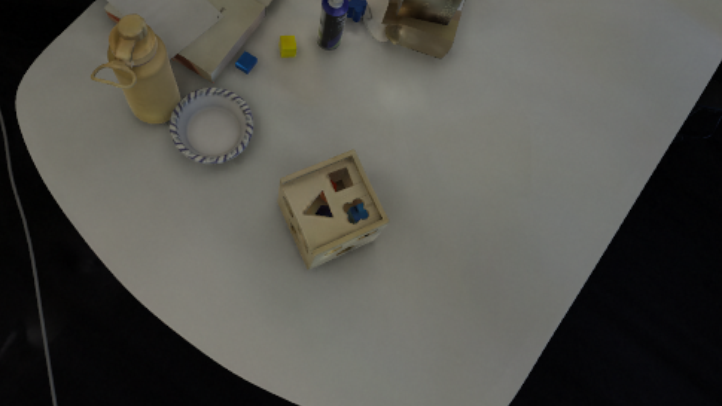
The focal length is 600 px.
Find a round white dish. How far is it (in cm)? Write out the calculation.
Position in the image: (210, 136)
Endpoints: (170, 125), (253, 125)
Size in the image = 253 - 170 = 83 px
Physical size ~ 14.9 cm
Depth = focal length * physical size / size in the image = 600 * 14.9 / 83 = 107.7 cm
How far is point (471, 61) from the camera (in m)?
1.27
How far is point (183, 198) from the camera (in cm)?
108.3
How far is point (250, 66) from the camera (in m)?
1.17
